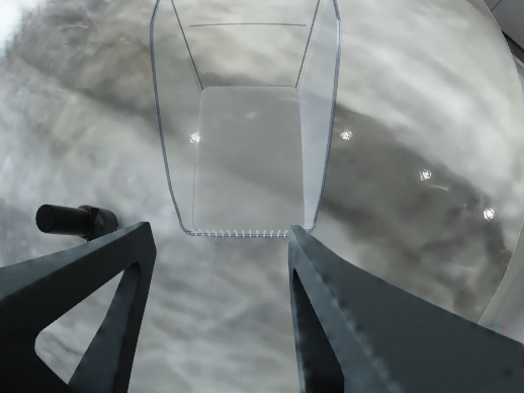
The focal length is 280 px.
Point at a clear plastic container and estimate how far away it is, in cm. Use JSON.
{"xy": [215, 68], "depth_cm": 21.1}
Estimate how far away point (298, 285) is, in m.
0.077
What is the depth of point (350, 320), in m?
0.032
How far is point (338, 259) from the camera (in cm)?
5.5
